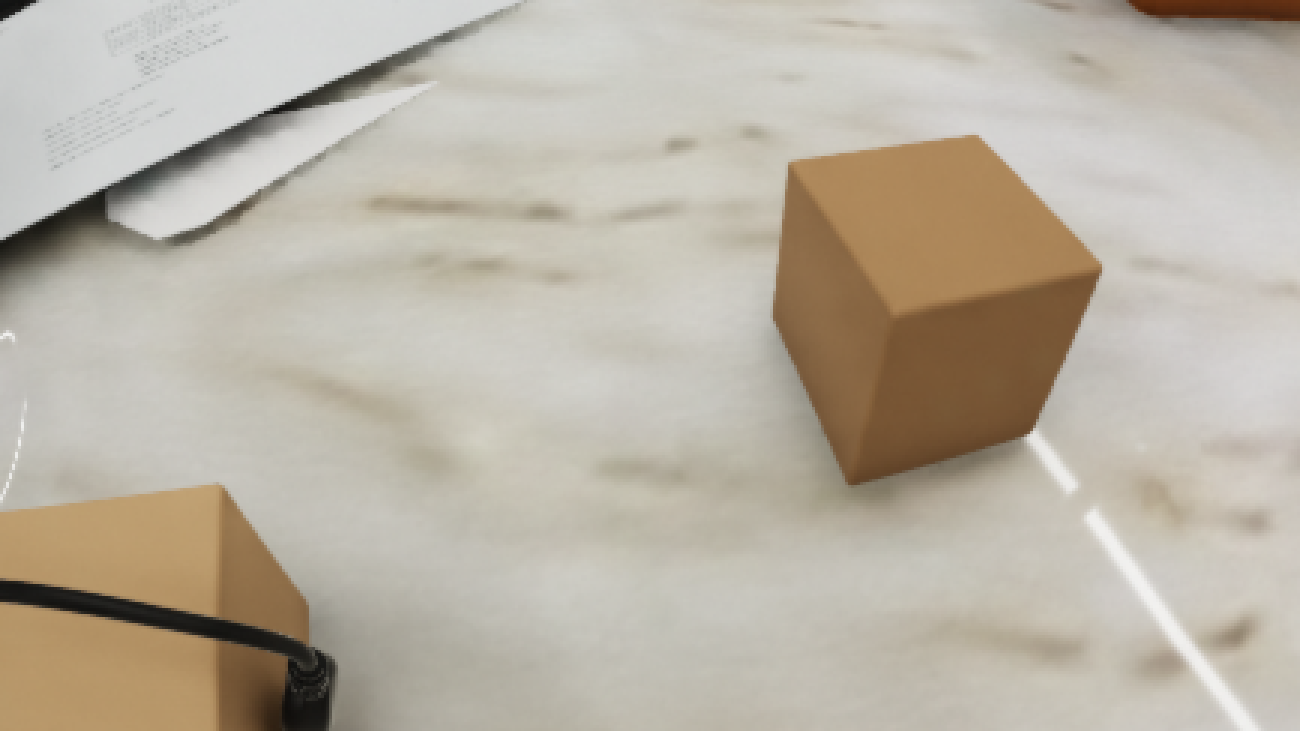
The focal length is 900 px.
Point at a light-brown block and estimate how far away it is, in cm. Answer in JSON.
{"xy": [960, 292], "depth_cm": 16.9}
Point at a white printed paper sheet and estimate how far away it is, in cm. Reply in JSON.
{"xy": [118, 61], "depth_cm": 31.7}
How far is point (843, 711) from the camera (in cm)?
16.9
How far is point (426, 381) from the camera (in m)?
0.23
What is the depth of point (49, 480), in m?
0.20
